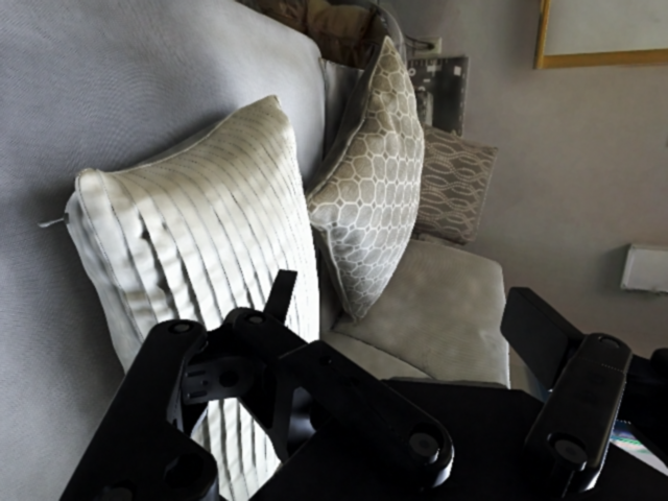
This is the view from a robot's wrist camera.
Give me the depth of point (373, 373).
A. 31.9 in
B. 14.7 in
A. 31.9 in
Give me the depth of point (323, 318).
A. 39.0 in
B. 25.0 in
A. 39.0 in
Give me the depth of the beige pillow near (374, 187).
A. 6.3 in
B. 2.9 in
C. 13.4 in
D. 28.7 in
D. 28.7 in
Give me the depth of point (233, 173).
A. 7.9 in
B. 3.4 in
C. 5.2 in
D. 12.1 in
D. 12.1 in
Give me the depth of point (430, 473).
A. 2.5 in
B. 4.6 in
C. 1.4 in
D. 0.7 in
A. 2.5 in
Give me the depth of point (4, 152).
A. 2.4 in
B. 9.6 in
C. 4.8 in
B. 9.6 in
